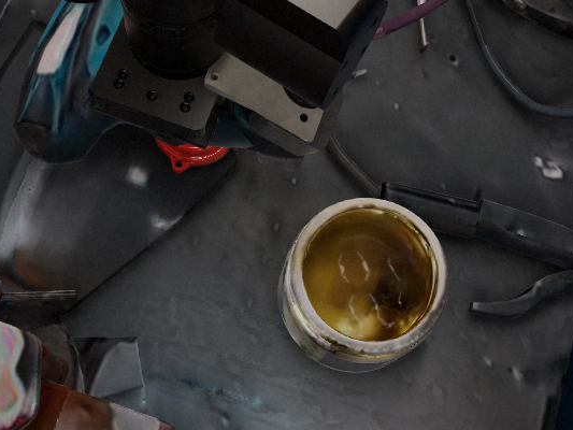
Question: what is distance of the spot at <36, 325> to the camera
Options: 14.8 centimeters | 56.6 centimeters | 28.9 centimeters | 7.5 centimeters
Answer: 56.6 centimeters

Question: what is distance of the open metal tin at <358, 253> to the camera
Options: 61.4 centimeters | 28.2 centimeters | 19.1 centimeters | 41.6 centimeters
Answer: 61.4 centimeters

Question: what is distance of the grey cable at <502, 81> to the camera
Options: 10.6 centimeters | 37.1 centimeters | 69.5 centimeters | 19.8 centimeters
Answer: 69.5 centimeters

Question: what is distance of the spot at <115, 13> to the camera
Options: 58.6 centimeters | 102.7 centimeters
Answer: 58.6 centimeters

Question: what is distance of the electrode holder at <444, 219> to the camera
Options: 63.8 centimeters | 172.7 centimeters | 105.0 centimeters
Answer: 63.8 centimeters

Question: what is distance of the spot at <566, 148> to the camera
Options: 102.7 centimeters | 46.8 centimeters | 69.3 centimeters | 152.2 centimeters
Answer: 69.3 centimeters

